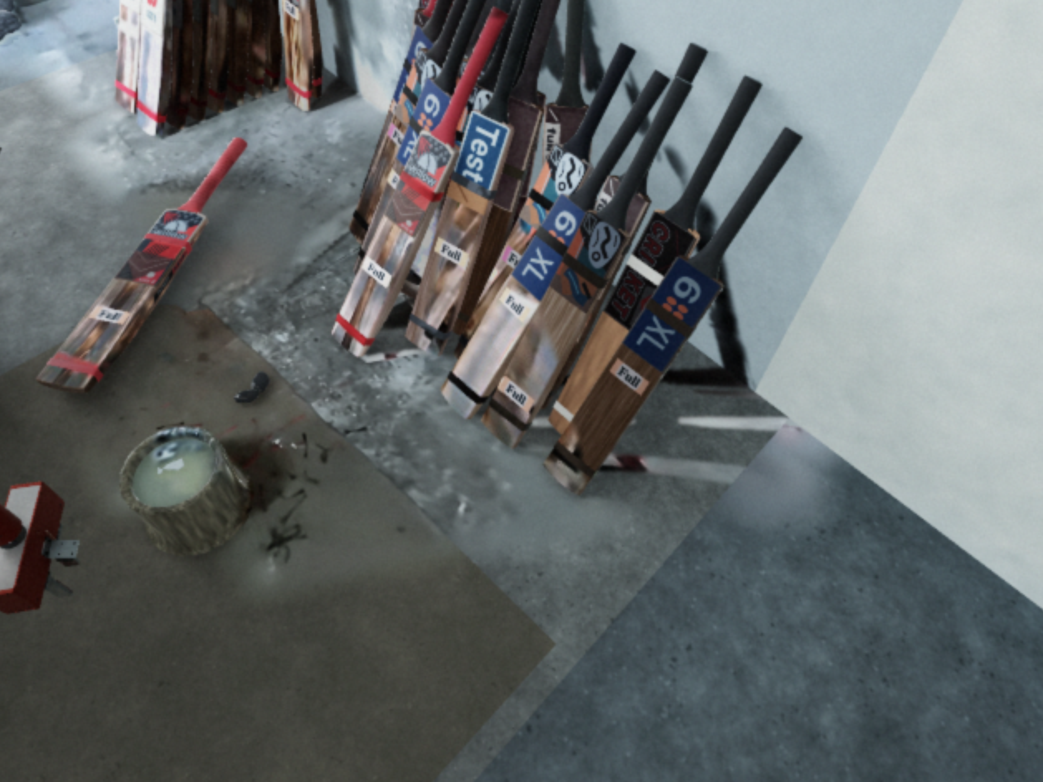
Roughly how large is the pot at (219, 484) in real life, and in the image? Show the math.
Physical span ~ 25.6 cm
Opposite edges: (147, 439), (225, 542)
Apparent span = sqrt((225 - 147)**2 + (542 - 439)**2) = 129 px
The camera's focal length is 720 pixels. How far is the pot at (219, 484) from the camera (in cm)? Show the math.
Distance from the camera = focal length * physical span / apparent span = 720 * 25.6 / 129 = 142.9 cm
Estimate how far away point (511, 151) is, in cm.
157.0
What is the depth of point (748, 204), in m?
1.302
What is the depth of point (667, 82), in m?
1.398
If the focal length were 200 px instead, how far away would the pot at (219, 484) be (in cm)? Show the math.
Distance from the camera = focal length * physical span / apparent span = 200 * 25.6 / 129 = 39.7 cm
